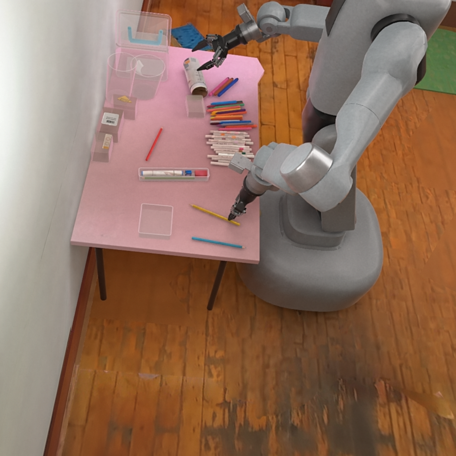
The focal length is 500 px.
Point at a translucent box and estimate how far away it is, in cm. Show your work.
Position in the image: (108, 124)
Opposite edges: (98, 121), (122, 127)
Size in pixels = sqrt((122 - 98)^2 + (127 - 121)^2) = 25 px
True size: about 8.1 cm
Depth = focal length * true size / size in pixels = 500 * 8.1 / 25 = 162.0 cm
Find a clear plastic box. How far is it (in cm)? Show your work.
Position in the image: (154, 228)
Opposite edges: (139, 220), (172, 223)
Size in pixels = sqrt((172 - 139)^2 + (223 - 220)^2) = 33 px
True size: about 9.8 cm
Depth = focal length * true size / size in pixels = 500 * 9.8 / 33 = 148.5 cm
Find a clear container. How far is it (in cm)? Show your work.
Position in the image: (115, 85)
Opposite edges: (120, 94), (122, 52)
Size in pixels = sqrt((122 - 120)^2 + (94 - 52)^2) = 42 px
True size: about 13.8 cm
Depth = focal length * true size / size in pixels = 500 * 13.8 / 42 = 164.3 cm
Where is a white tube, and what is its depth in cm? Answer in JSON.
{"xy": [197, 83], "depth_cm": 178.8}
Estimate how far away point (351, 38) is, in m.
1.141
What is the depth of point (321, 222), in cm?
179.6
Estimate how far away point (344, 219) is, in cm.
170.6
